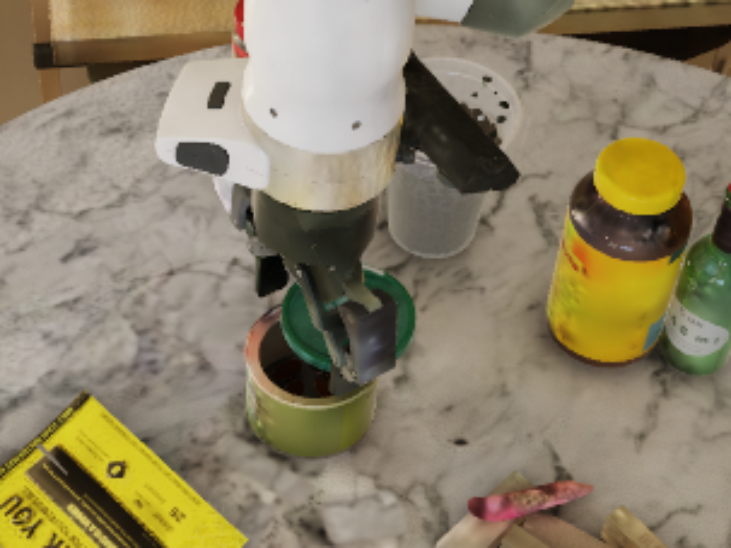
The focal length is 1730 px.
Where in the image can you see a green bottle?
[710, 329]

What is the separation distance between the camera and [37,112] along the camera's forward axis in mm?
1294

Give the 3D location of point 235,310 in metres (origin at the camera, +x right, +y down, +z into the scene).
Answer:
(-0.089, 0.025, 1.186)

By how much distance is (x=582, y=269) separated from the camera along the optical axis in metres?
1.109

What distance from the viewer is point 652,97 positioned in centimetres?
134.7

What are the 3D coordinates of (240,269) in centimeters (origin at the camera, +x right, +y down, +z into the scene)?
(-8.7, -0.3, 120.9)

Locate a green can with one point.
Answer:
[343, 418]

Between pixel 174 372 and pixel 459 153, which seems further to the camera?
pixel 174 372

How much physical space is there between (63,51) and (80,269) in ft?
0.876

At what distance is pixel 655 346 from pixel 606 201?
0.486 feet

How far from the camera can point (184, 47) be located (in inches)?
55.64

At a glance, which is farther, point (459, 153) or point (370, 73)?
point (459, 153)

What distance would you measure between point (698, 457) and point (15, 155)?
1.747 feet

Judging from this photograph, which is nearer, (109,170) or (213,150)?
(213,150)

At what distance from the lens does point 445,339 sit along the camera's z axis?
118.1cm

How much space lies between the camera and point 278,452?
1.113 m

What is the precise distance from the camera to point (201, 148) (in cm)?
93.2

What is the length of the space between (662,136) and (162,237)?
39.1 centimetres

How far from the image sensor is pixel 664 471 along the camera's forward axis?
44.21 inches
